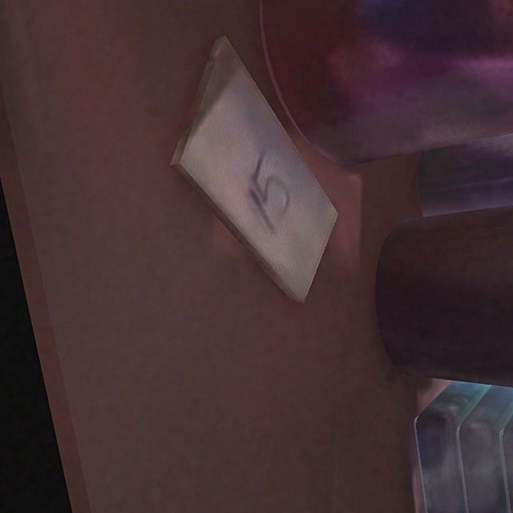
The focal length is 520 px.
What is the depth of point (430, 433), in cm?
34.8
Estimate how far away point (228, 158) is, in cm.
22.7
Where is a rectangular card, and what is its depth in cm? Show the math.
Position in the image: (296, 211)
Edges: (194, 96), (312, 281)
Apparent span = √((312 − 194)² + (281 − 96)²) = 219 px
Physical span ≈ 10.9 cm
Depth = focal length × physical span ÷ apparent span = 520 × 10.9 ÷ 219 = 25.9 cm
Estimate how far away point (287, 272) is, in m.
0.253
